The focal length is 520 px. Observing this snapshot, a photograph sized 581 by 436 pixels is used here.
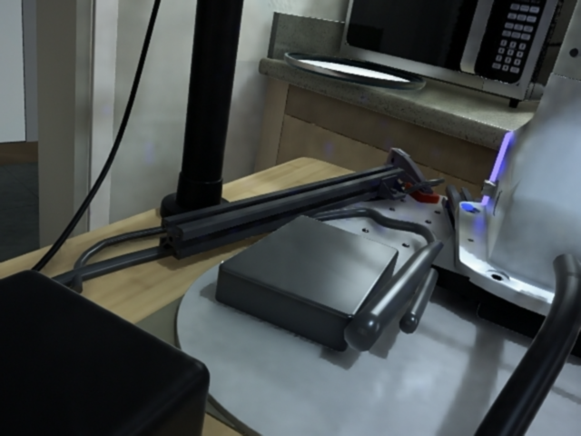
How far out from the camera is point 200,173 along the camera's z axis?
0.431 metres

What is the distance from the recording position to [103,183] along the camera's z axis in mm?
996

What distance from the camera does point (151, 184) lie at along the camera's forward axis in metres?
1.091

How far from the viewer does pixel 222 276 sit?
32.3 cm

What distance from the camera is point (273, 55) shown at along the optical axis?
1.170m

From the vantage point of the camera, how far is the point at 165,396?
0.622 ft

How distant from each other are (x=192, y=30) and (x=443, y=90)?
22.50 inches

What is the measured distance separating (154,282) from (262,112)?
0.937 meters

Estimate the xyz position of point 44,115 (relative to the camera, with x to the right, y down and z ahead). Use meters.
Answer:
(-0.481, -0.199, 1.010)

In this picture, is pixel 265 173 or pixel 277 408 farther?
pixel 265 173

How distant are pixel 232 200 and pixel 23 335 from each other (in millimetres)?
321

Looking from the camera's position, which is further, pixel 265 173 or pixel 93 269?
pixel 265 173

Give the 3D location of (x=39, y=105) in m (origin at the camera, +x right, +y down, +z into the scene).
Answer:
(-0.493, -0.220, 1.017)

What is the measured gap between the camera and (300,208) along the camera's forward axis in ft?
1.555

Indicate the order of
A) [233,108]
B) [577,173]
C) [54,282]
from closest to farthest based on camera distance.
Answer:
[54,282] < [577,173] < [233,108]

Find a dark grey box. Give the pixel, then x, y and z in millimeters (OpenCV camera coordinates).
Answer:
(310, 281), at (13, 40, 325)

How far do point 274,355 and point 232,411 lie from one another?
0.165 ft

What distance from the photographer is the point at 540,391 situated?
0.725 feet
